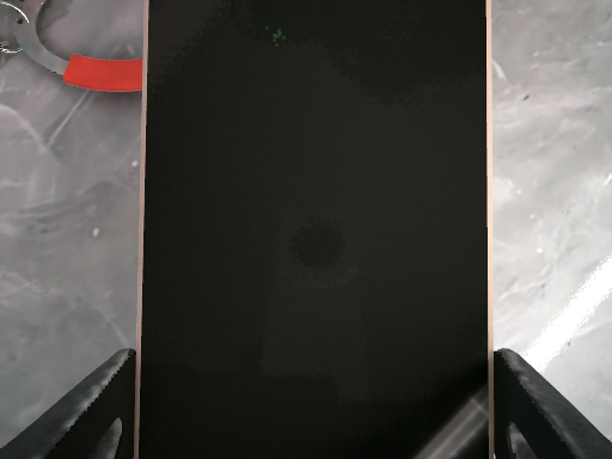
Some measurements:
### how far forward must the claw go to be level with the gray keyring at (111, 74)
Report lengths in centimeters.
I'd say 15.6 centimeters.

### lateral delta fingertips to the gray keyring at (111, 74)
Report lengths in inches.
That's 4.0 inches to the left.

